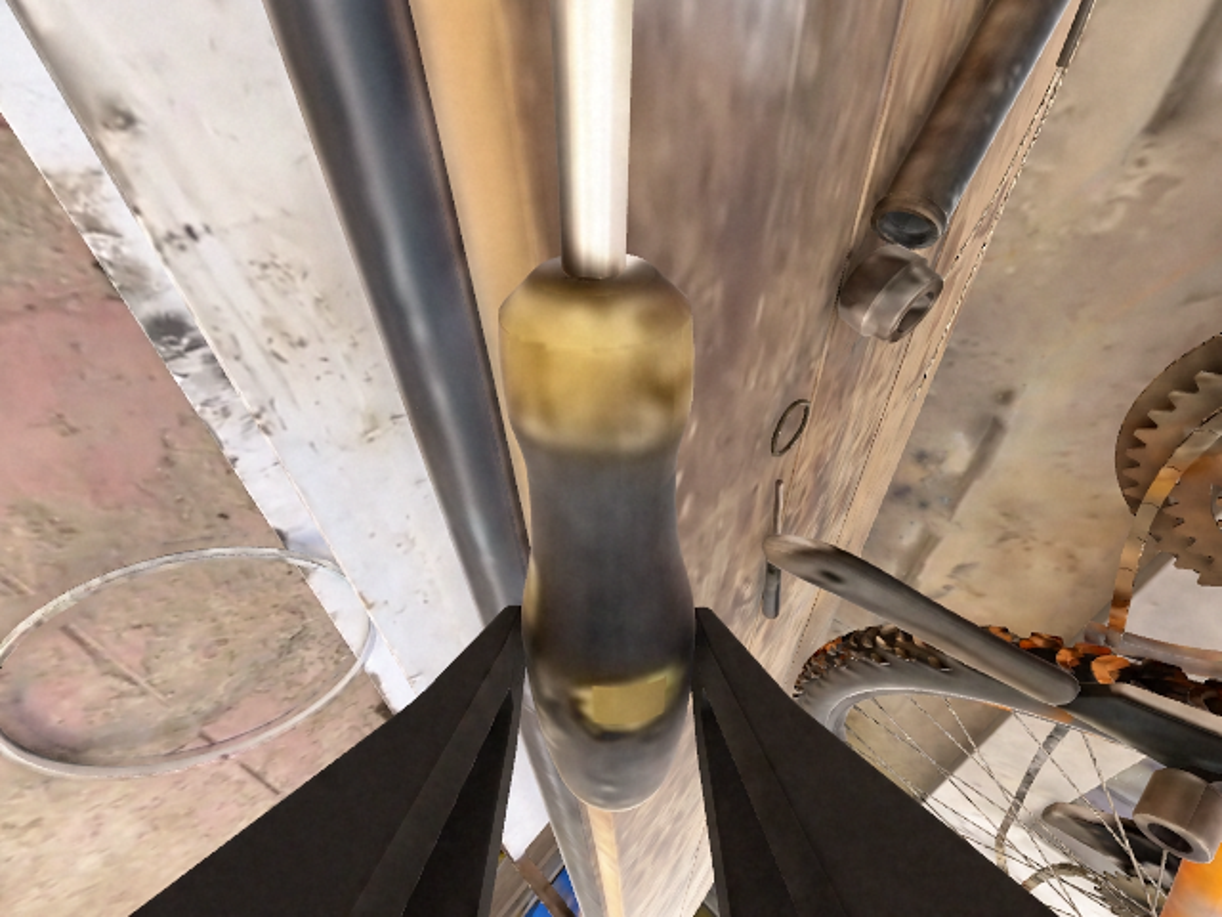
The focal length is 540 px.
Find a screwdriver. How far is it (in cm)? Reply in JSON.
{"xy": [598, 640], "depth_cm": 8.2}
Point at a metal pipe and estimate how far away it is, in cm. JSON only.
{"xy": [969, 130], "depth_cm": 17.7}
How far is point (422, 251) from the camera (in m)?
0.107
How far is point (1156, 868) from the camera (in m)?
0.434
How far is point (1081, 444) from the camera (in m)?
0.519
